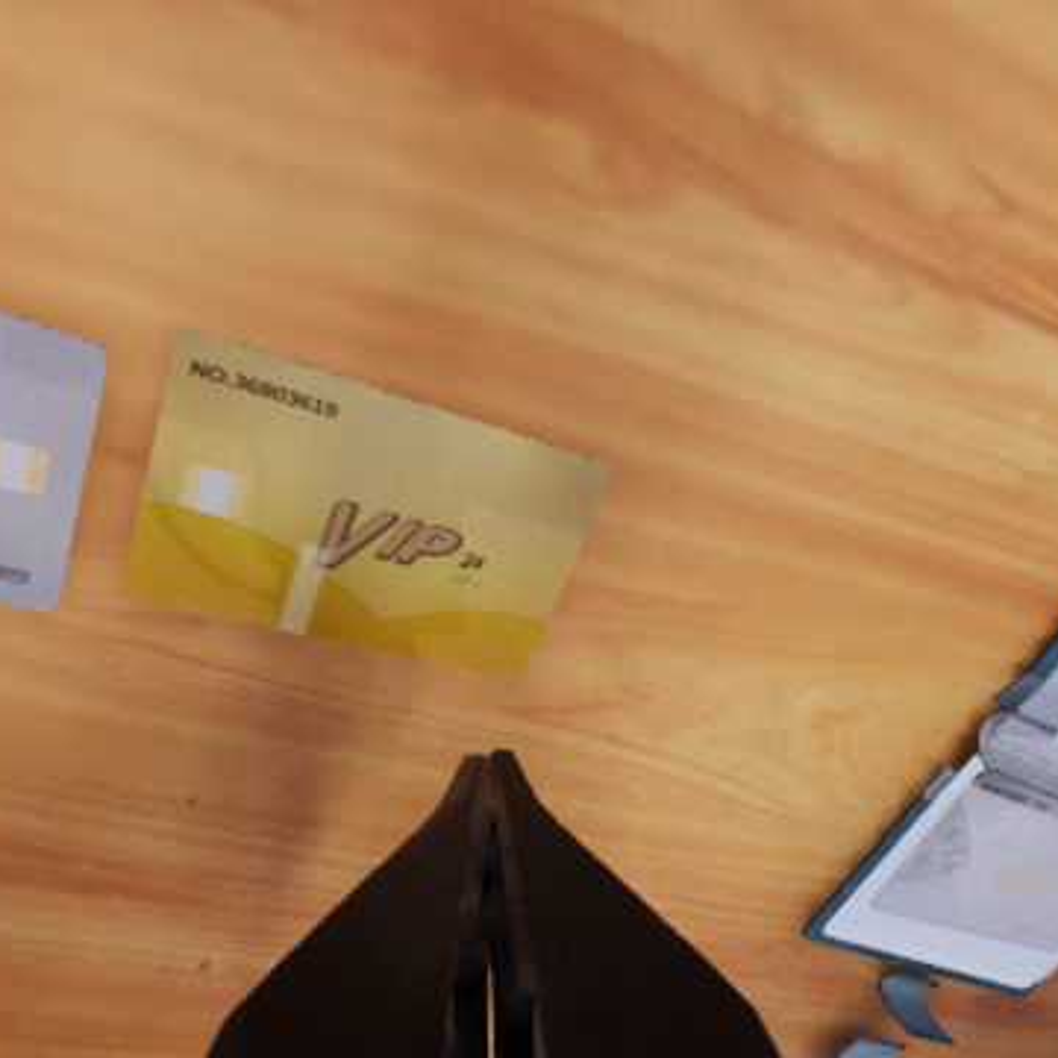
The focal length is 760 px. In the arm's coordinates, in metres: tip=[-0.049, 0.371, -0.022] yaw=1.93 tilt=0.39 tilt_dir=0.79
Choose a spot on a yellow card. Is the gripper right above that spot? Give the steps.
Yellow card: pixel (480, 565)
Where the gripper would land: (463, 711)
Offset right in the picture ≈ 0.004 m
Offset up in the picture ≈ 0.038 m
Picture right, in the arm's axes = (cos(yaw), sin(yaw)) = (cos(1.93), sin(1.93)) = (-0.352, 0.936)
Picture up, in the arm's axes = (-sin(yaw), cos(yaw)) = (-0.936, -0.352)
Move = offset right · picture right + offset up · picture up = 0.004 · (-0.352, 0.936) + 0.038 · (-0.936, -0.352) = (-0.037, -0.010) m
New position = tip + move = (-0.049, 0.371) + (-0.037, -0.010) = (-0.086, 0.361) m
Length of the move = √((-0.037)² + (-0.010)²) = 0.038 m
Lined up (within 0.02 m)? 0.038 ≥ 0.02, so no
